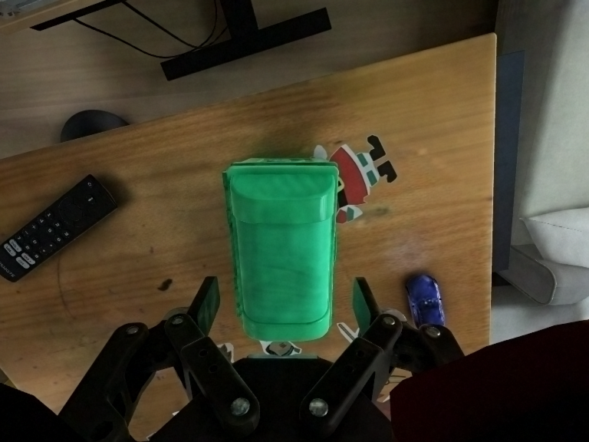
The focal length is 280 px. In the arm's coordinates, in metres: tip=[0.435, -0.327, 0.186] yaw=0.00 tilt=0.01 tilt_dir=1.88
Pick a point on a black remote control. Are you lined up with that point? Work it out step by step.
Black remote control: at (59, 233)
Where the gripper would land: (289, 224)
Offset right in the image ≈ -0.223 m
Offset up in the image ≈ -0.004 m
Image right, in the arm's axes = (cos(yaw), sin(yaw)) = (cos(0.00), sin(0.00)) = (1.000, 0.000)
Image up, in the arm's axes = (-sin(yaw), cos(yaw)) = (0.000, 1.000)
Move = offset right × image right + offset up × image up = -0.223 × (1.000, 0.000) + (-0.004) × (0.000, 1.000) = (-0.223, -0.004) m
New position = tip + move = (0.435, -0.327) + (-0.223, -0.004) = (0.212, -0.331) m
Distance to move = √((-0.223)² + (-0.004)²) = 0.223 m
Lined up (within 0.02 m)? 0.223 ≥ 0.02, so no
